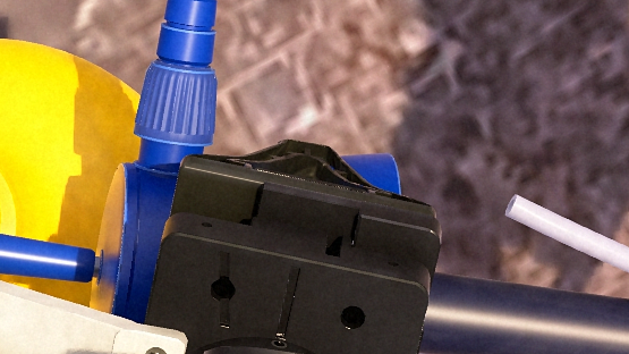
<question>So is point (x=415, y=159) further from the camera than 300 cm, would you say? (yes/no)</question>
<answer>no</answer>
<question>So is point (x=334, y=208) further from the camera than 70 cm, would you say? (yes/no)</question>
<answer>yes</answer>
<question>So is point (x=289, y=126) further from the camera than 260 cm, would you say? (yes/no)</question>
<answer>no</answer>
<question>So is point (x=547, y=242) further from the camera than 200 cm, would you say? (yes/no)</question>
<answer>no</answer>
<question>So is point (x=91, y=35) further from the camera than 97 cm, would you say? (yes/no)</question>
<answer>yes</answer>
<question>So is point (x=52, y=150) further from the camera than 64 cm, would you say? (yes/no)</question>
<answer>yes</answer>
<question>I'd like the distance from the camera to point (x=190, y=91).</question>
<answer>I'd estimate 95.7 cm.</answer>
